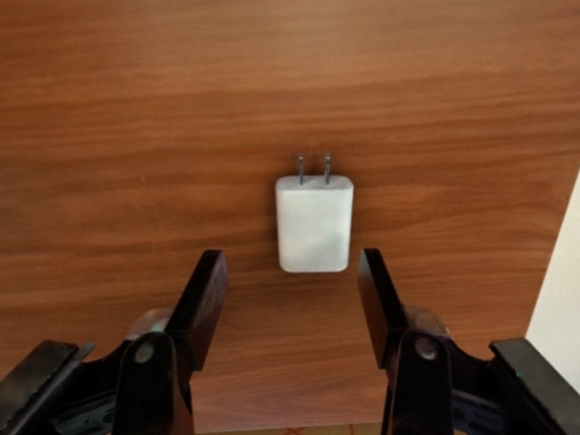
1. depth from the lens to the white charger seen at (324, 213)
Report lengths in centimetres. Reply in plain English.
Roughly 12.7 cm.
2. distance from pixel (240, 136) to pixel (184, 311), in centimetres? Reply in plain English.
Best guess: 8.7 cm.
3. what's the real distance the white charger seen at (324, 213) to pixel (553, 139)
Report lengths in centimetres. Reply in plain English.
Around 12.8 cm.
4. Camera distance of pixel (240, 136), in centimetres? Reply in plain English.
Approximately 13.6 cm.
